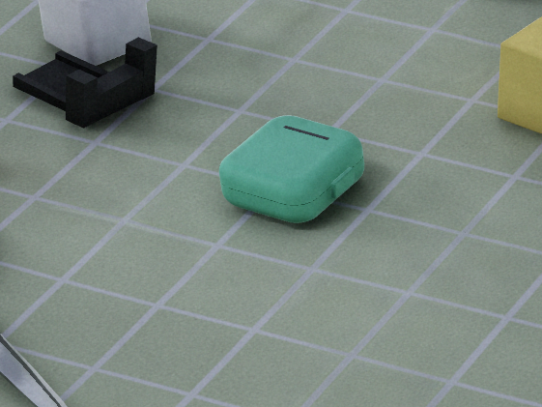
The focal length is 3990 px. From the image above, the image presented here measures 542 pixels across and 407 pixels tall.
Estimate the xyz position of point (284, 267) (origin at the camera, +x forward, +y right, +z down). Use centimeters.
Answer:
(145.6, 0.5, 2.3)

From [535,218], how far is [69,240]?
173 mm

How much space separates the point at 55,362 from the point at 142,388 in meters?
0.036

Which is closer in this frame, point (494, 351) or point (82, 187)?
point (494, 351)

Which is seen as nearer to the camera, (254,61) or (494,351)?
(494,351)

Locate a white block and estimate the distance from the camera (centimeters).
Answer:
[115,14], 158.6 centimeters

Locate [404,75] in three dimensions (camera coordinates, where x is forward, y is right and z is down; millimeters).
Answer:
(1582, 53, -51)

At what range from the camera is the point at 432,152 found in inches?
60.17

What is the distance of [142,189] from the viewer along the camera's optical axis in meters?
1.505

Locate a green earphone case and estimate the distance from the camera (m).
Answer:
(275, 187), 1.472 m

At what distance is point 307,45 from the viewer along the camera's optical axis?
1604 mm

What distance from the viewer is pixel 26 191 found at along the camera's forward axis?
1.505 meters

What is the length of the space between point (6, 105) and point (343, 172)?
15.3 centimetres

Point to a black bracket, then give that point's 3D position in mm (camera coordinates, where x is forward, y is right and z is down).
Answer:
(56, 77), at (1576, -85, -50)

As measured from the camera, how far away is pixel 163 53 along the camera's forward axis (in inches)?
62.97

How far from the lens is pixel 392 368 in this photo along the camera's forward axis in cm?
139.6

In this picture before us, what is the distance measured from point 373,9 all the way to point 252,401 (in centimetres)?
29.6

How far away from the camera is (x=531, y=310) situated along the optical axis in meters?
1.428

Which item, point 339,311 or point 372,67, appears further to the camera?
point 372,67

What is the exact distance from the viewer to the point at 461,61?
159.2 centimetres
